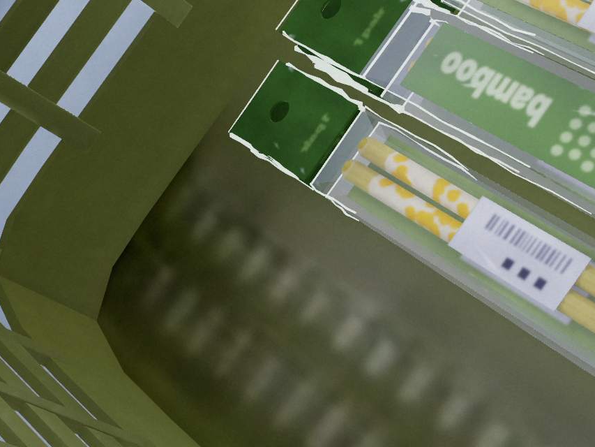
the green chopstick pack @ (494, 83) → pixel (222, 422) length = 11.0 cm
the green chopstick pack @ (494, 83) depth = 40.1 cm
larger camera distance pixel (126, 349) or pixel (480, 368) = pixel (126, 349)
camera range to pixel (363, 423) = 40.6 cm
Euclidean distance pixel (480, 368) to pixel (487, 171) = 5.3 cm
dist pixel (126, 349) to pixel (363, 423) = 8.7 cm
